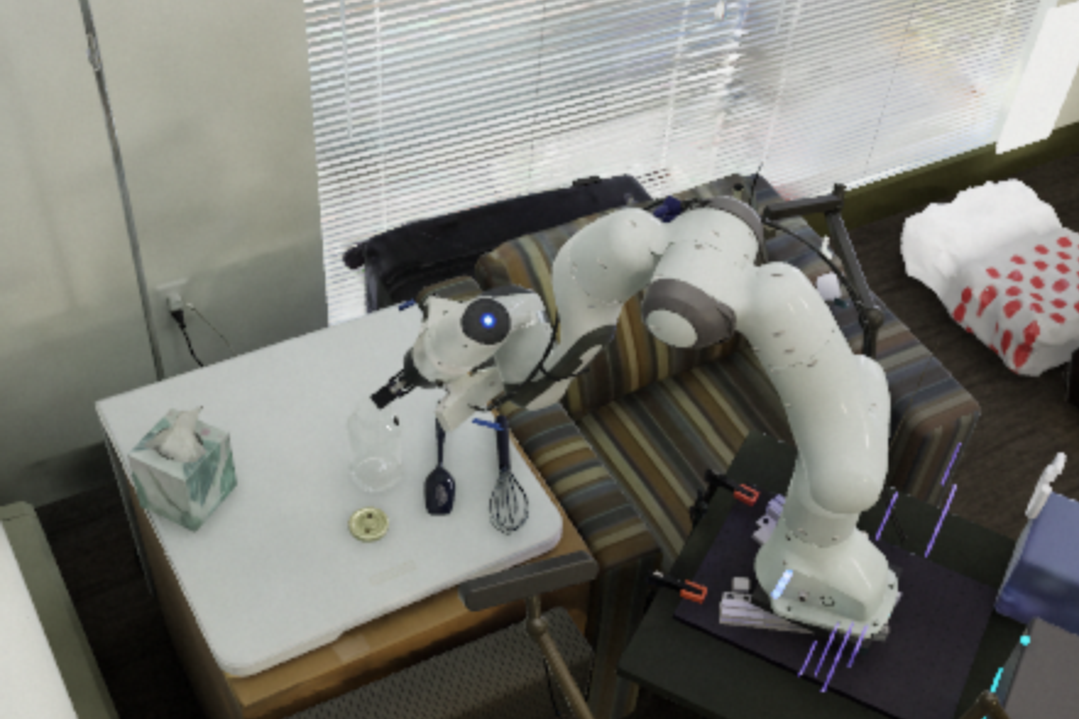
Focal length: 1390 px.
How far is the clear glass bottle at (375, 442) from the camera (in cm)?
222.9
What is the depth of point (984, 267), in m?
3.621
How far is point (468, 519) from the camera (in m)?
2.321
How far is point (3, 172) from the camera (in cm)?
244.5
